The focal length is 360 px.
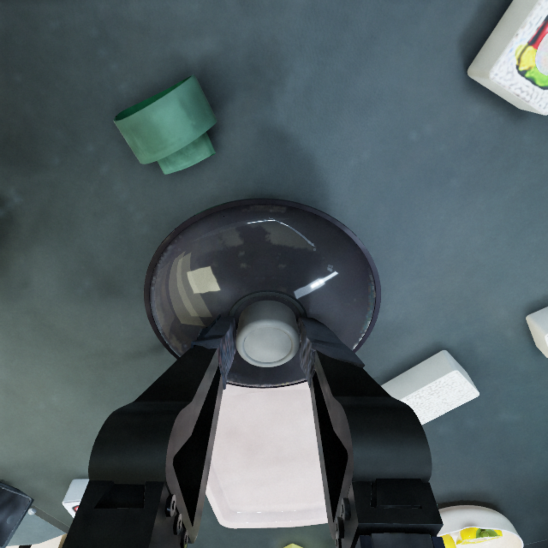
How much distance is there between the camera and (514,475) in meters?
0.357

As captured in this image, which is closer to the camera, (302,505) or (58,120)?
(58,120)

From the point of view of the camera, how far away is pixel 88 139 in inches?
7.25

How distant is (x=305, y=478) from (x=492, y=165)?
0.312 meters

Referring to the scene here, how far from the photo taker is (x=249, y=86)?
0.173m

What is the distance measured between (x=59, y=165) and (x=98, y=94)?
0.044 metres

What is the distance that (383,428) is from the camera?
0.093m

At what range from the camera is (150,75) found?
17.0 centimetres

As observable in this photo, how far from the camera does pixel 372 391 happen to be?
0.368 ft

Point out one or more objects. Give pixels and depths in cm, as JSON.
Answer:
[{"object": "green bands", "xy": [157, 119], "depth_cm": 15.4}]

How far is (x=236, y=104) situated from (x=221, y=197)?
48 millimetres

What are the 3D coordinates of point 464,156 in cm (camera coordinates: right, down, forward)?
(10.1, -6.2, 19.1)

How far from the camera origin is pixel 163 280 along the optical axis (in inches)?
6.34

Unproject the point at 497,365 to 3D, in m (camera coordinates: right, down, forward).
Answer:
(0.169, 0.069, 0.275)

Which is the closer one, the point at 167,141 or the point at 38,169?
the point at 167,141

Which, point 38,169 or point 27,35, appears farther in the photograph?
point 38,169

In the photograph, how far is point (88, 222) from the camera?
0.208 meters

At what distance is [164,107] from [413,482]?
0.522 ft
